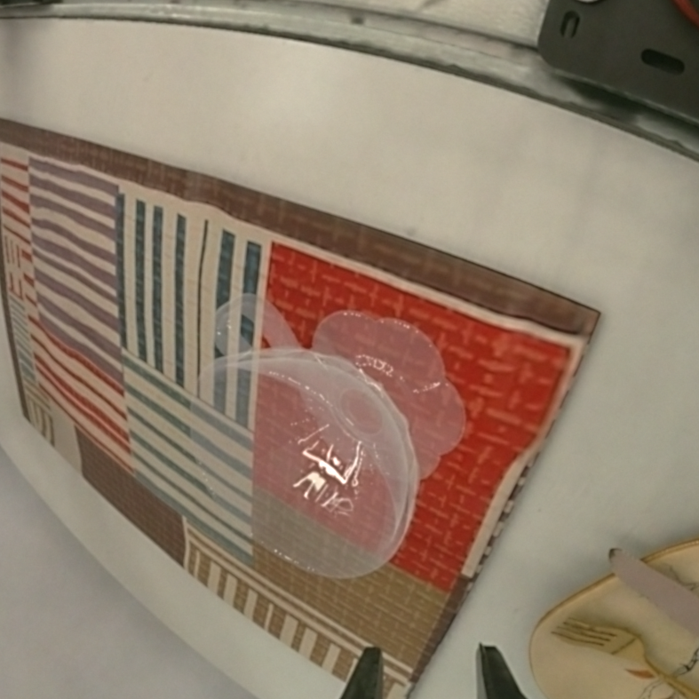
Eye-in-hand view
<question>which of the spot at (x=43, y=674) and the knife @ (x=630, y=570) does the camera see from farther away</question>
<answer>the spot at (x=43, y=674)</answer>
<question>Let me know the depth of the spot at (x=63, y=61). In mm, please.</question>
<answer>approx. 336 millimeters</answer>
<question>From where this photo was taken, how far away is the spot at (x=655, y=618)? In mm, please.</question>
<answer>approx. 214 millimeters</answer>
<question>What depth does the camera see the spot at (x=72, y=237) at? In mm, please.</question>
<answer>approx. 391 millimeters</answer>
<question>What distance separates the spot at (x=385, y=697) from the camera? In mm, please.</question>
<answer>approx. 377 millimeters</answer>
